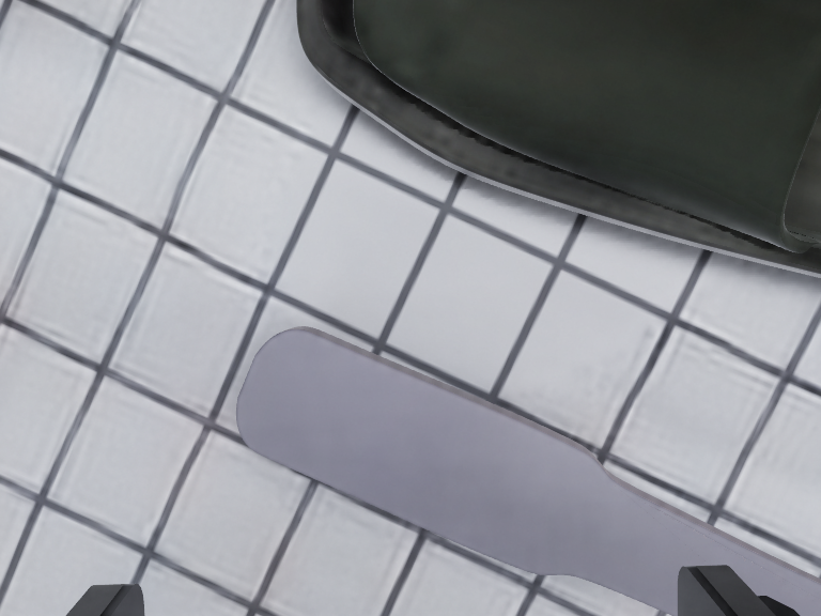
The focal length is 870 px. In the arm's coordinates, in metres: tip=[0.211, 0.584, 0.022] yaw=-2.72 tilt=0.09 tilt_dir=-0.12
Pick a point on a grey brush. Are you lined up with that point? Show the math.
Grey brush: pixel (536, 490)
Where the gripper would land: (434, 481)
Gap right in the picture ≈ 0.027 m
Gap up in the picture ≈ -0.002 m
Picture right, in the arm's axes = (cos(yaw), sin(yaw)) = (cos(-2.72), sin(-2.72)) = (-0.912, -0.409)
Picture up, in the arm's axes = (-sin(yaw), cos(yaw)) = (0.409, -0.912)
Move = gap right · picture right + gap up · picture up = 0.027 · (-0.912, -0.409) + (-0.002) · (0.409, -0.912) = (-0.025, -0.009) m
New position = tip + move = (0.211, 0.584) + (-0.025, -0.009) = (0.186, 0.575) m
Distance to move = √((-0.025)² + (-0.009)²) = 0.027 m
Lined up (within 0.02 m)? 0.027 ≥ 0.02, so no
